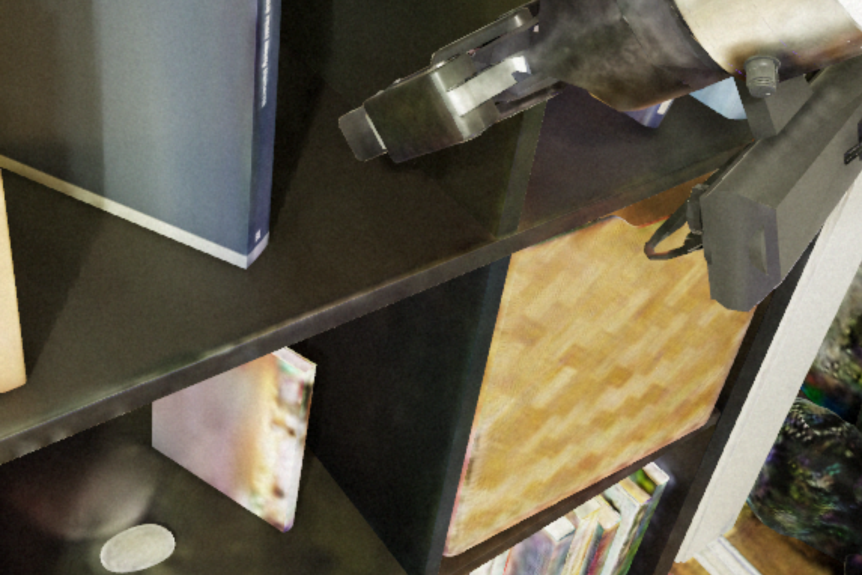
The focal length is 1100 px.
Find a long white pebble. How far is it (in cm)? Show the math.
Location: (140, 545)
Edge pixels: (101, 560), (172, 536)
Size in pixels = √((172 - 101)² + (560 - 536)²) = 75 px
Real size ≈ 5.2 cm
Distance from the camera = focal length · real size / size in pixels = 1100 · 5.2 / 75 = 76.3 cm
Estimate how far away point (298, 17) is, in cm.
73.1
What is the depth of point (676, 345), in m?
0.875
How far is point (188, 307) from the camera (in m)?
0.547
